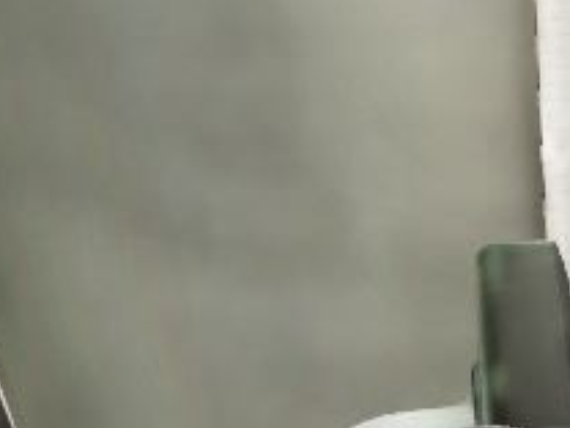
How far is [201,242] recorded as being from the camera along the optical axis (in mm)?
189

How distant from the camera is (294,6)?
0.592ft

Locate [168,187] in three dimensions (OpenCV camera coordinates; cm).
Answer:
(-1.1, -0.3, 18.7)

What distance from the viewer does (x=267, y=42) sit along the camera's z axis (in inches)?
7.15

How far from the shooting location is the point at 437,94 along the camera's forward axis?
183 mm

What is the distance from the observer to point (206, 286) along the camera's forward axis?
0.191 meters

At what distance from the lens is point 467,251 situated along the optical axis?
188 mm

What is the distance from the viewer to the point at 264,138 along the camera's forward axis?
18.5 cm

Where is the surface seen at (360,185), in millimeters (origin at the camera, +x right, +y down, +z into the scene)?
(7, -3, 186)

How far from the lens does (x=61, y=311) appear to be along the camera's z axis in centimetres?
19.2

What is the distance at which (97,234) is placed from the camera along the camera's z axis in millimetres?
189

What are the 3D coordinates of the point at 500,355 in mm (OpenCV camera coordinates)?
(16, 11, 139)

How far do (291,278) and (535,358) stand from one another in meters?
0.055

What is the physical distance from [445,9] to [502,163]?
0.054ft
